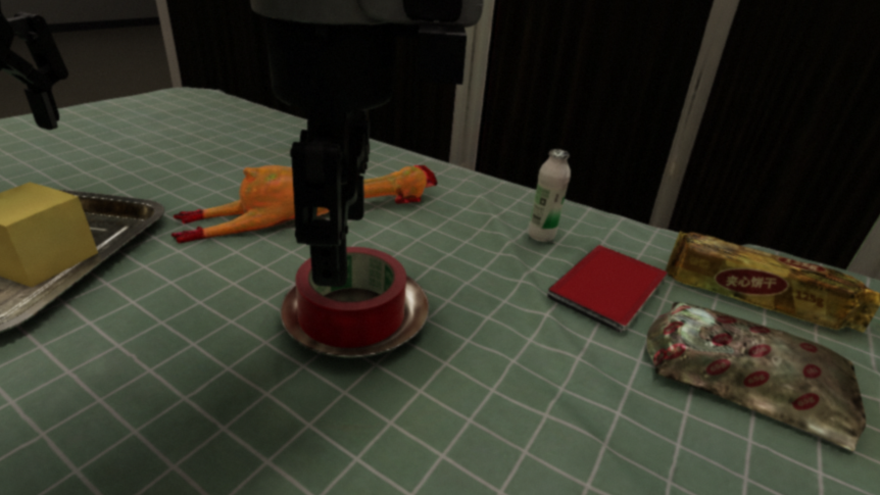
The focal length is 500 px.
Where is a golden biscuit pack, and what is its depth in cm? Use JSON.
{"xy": [817, 300], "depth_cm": 51.6}
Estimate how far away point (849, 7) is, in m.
0.709
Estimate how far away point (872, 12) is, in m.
0.677
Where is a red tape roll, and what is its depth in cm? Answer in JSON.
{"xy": [372, 314], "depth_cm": 42.9}
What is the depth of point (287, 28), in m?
0.265
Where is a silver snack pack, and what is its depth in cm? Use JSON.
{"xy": [789, 365], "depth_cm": 41.5}
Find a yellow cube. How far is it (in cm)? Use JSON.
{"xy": [33, 237], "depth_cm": 47.3}
